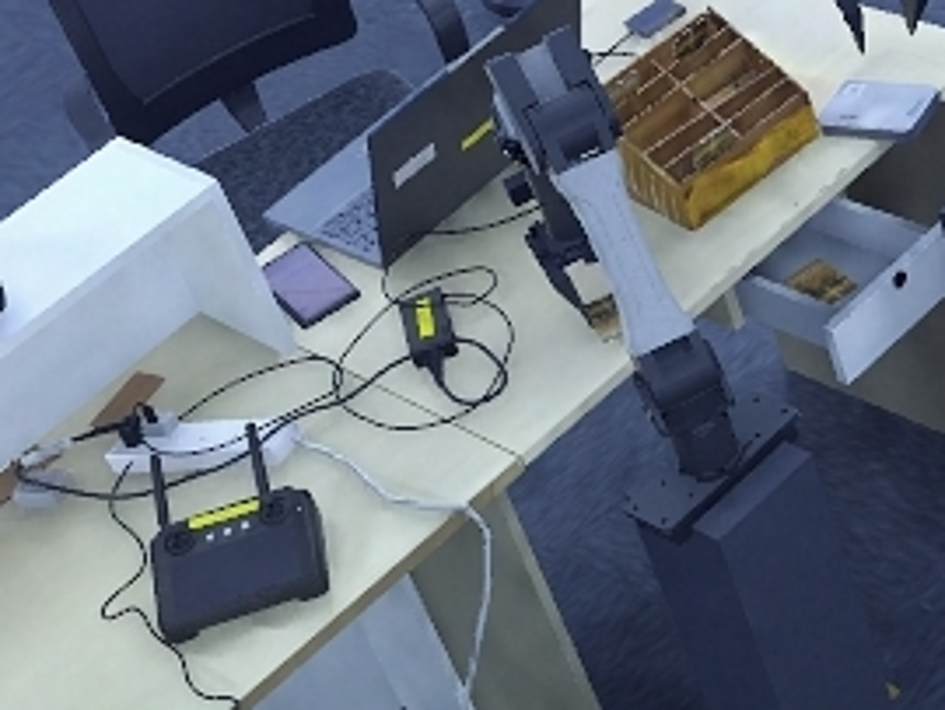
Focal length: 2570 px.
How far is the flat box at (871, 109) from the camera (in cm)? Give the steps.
Real size ≈ 12.7 cm
Endpoints: (826, 106), (930, 115)
Size in pixels = sqrt((930 - 826)^2 + (115 - 106)^2) = 104 px
Distance = focal length * real size / size in pixels = 2570 * 12.7 / 104 = 313.8 cm
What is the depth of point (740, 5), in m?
3.266
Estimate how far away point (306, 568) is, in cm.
267.5
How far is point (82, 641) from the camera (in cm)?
276.3
